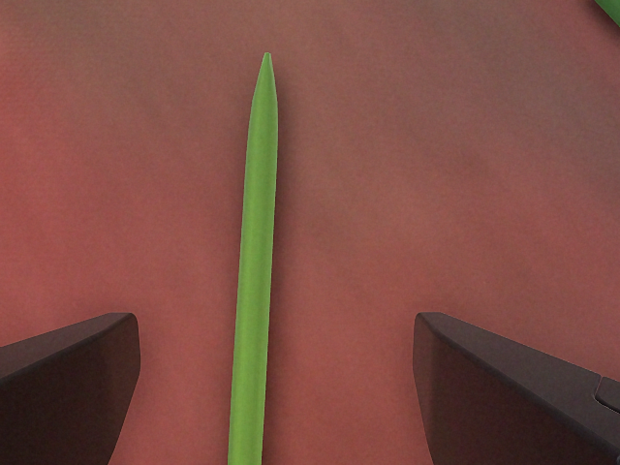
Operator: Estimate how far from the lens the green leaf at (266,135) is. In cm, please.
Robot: approx. 12.0 cm
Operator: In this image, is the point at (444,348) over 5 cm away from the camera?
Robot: yep
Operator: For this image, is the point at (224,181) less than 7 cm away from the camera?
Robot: nope
